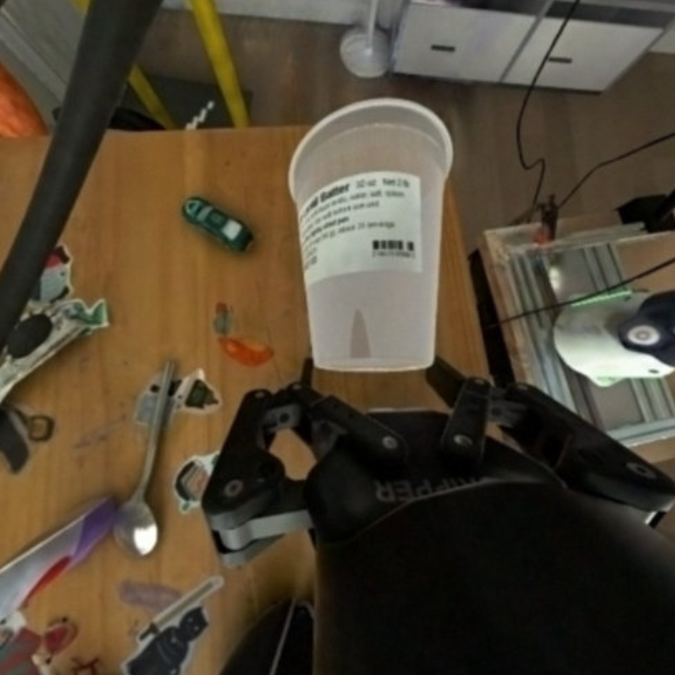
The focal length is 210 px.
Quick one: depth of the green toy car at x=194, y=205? ~19.4cm
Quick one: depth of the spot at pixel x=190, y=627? ~16.0cm
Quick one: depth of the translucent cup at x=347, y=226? ~11.5cm
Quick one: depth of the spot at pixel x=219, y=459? ~6.8cm
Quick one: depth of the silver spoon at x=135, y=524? ~15.4cm
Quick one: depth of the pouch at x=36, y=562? ~11.8cm
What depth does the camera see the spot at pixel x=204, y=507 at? ~5.5cm
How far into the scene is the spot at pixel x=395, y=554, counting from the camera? ~3.4cm
